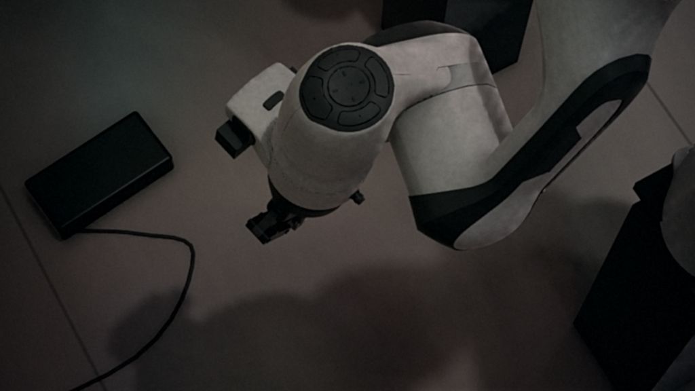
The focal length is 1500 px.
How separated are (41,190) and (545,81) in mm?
1064

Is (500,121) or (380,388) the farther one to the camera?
(380,388)

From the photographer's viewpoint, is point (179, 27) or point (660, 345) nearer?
point (660, 345)

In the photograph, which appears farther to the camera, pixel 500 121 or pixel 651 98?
pixel 651 98

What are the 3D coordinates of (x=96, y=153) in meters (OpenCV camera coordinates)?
(-0.334, -0.055, 1.993)

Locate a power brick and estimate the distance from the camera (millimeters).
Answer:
[113, 156], 1992 millimeters

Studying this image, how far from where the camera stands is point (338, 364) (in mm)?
1929

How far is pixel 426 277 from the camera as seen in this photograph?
1976mm

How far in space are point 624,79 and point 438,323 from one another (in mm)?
953

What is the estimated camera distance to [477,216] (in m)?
1.149

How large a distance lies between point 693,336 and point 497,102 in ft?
1.741

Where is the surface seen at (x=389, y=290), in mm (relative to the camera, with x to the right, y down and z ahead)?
(56, 124, 1969)

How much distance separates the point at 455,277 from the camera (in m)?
1.977

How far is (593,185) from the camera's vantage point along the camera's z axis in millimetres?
2031

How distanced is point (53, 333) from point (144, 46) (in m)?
0.431

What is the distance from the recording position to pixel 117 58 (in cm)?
209.4

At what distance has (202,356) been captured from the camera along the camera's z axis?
1.930 m

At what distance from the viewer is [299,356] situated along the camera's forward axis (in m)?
1.932
